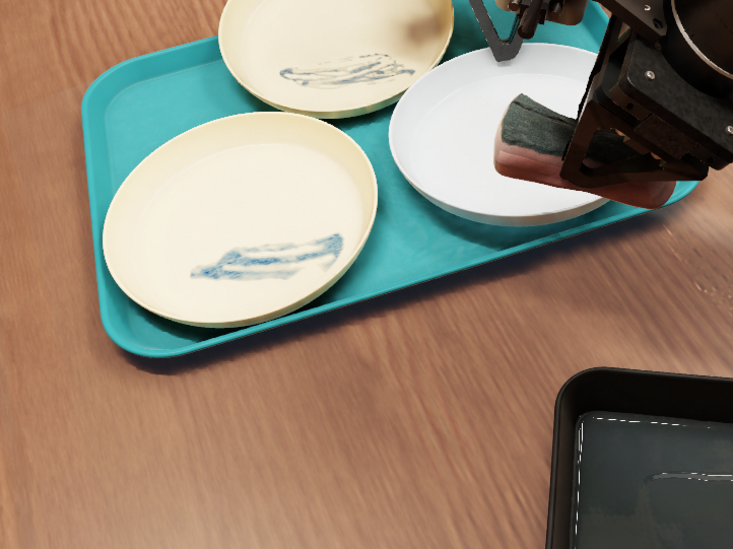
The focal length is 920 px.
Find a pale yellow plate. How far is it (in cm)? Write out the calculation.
Position in the image: (247, 224)
Edge pixels: (107, 264), (375, 175)
Apparent size = √((375 - 107)² + (264 - 175)²) = 282 px
Actual size ≈ 18.5 cm
Depth = focal length × actual size / apparent size = 920 × 18.5 / 282 = 60.4 cm
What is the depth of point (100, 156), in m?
0.678
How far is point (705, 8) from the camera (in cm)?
38.6
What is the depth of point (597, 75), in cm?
42.6
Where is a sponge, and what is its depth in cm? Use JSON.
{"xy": [524, 149], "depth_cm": 47.9}
